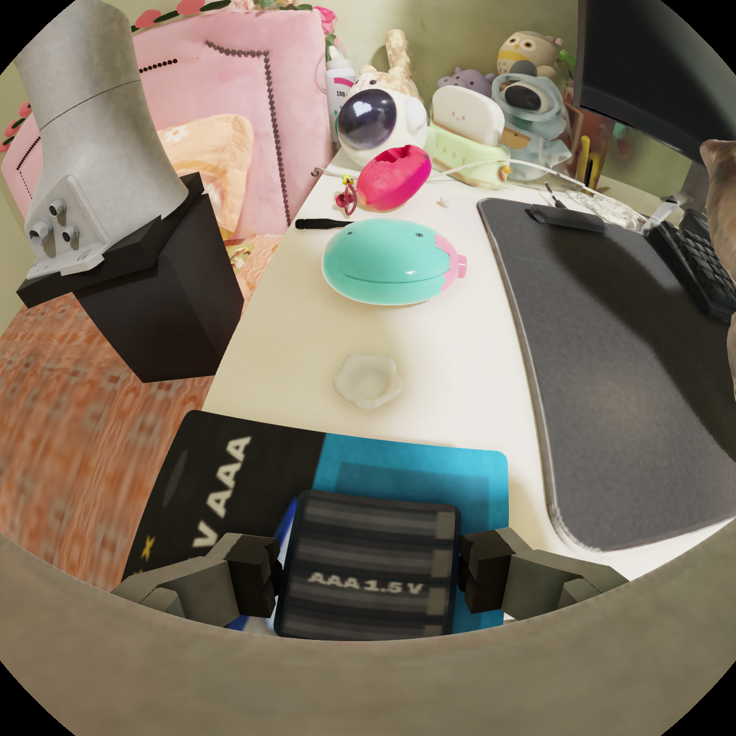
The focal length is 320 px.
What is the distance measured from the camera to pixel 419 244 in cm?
16.4

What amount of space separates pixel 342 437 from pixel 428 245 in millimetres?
114

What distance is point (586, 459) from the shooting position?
0.391 ft

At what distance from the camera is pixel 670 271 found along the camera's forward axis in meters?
0.216

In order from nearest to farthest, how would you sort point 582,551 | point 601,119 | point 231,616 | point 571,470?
point 231,616 < point 582,551 < point 571,470 < point 601,119

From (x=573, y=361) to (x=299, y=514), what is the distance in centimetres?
15.4

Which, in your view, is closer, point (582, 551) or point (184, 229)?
point (582, 551)

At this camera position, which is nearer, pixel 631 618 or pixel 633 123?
pixel 631 618

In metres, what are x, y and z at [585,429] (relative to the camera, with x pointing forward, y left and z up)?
(0.128, -0.103, -0.029)

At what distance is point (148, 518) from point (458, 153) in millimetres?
381

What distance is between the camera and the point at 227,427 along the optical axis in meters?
0.108

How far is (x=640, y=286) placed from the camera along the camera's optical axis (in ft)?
0.643

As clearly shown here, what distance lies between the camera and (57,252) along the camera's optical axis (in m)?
0.209

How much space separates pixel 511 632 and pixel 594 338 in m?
0.184

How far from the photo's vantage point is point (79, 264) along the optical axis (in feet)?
0.647

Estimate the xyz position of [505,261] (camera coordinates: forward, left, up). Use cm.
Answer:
(20.4, -9.6, 7.4)

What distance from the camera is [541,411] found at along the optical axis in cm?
13.5
